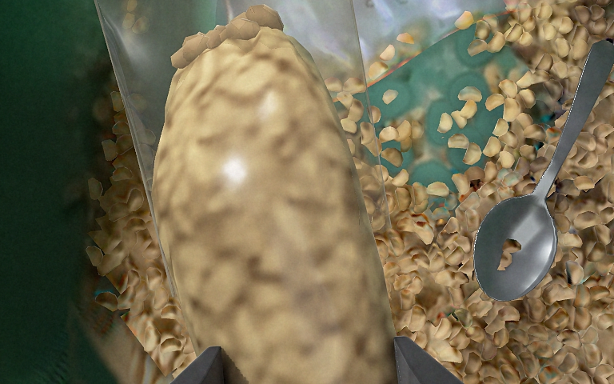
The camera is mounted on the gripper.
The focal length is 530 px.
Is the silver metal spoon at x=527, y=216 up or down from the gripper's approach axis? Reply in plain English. Move down.
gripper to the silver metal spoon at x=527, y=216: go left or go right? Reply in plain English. right
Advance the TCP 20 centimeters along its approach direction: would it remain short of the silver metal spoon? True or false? false
